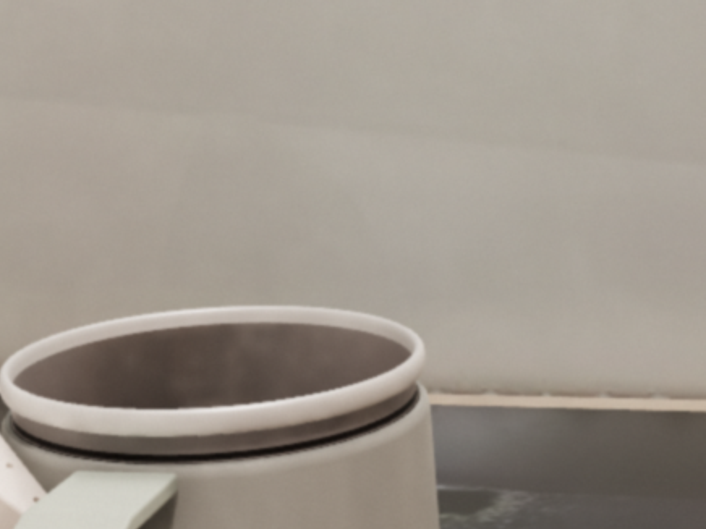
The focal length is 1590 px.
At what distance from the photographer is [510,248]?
0.63m

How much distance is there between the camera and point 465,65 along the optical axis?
0.62 m

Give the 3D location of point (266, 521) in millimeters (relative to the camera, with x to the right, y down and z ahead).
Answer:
(-16, 46, 286)

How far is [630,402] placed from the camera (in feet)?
2.05

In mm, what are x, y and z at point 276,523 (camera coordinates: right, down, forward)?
(-14, 47, 287)

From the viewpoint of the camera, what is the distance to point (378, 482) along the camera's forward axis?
0.30 metres

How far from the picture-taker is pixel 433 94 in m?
0.63

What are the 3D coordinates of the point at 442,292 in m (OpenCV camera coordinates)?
(0.036, 0.011, 0.642)

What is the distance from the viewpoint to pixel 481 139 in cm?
62.7

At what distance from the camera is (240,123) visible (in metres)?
0.65

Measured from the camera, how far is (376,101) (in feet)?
2.08

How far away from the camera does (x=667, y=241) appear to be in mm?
617
